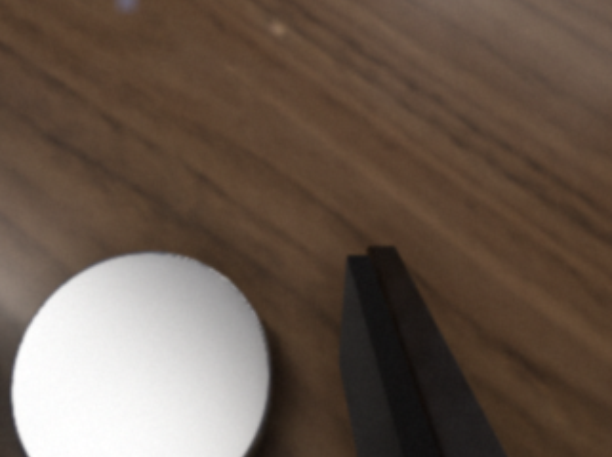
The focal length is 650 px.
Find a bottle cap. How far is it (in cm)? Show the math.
Position in the image: (172, 431)
Endpoints: (10, 386), (272, 386)
Size in the image = 272 - 10 = 262 px
Actual size ≈ 3.7 cm
Distance = focal length × actual size / size in the image = 650 × 3.7 / 262 = 9.2 cm
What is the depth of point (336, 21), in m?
0.14
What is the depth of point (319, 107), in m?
0.13
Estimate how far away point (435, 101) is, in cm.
12.8
